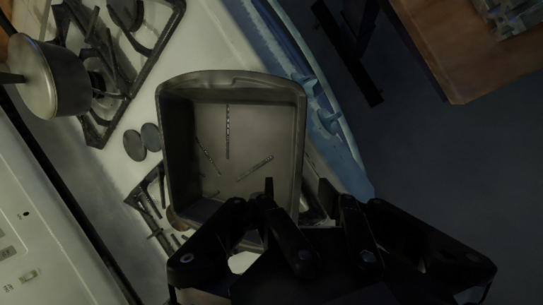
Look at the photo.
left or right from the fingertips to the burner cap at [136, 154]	Left
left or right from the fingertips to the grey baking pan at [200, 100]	Left
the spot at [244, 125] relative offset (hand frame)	Left by 6 cm, up by 5 cm and forward by 10 cm
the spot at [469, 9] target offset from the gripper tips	Right by 22 cm, up by 19 cm and forward by 7 cm
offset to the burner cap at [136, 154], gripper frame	Left by 34 cm, down by 3 cm and forward by 24 cm
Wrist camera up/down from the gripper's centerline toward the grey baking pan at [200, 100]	Up
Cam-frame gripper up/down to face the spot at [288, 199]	Down
